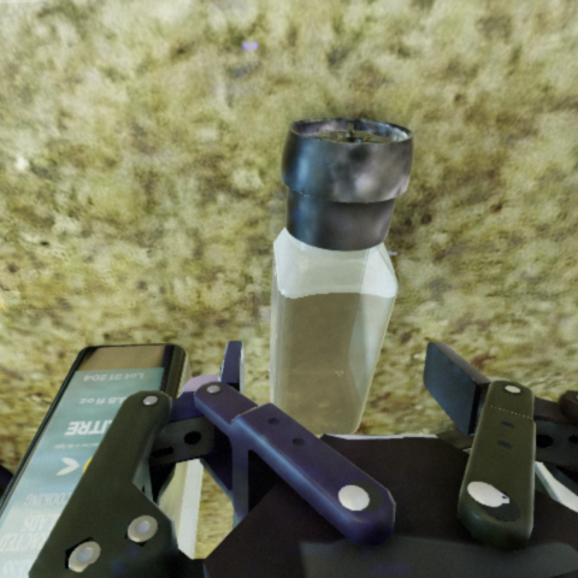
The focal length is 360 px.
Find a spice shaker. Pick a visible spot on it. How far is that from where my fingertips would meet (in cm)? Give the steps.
Where the fingertips would meet: pixel (330, 351), depth ≈ 17.0 cm
Spice shaker: pixel (325, 290), depth ≈ 15.3 cm
Forward = object depth - fingertip depth = 15.3 - 17.0 = -1.7 cm
Right of the fingertips ≈ -0.5 cm
Down from the fingertips ≈ -2.9 cm
Straight-line distance = √(forward² + right² + down²) = √((-1.7)² + (-0.5)² + (-2.9)²) = 3.4 cm
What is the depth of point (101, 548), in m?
0.06
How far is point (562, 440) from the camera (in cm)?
10.6
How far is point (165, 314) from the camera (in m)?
0.23
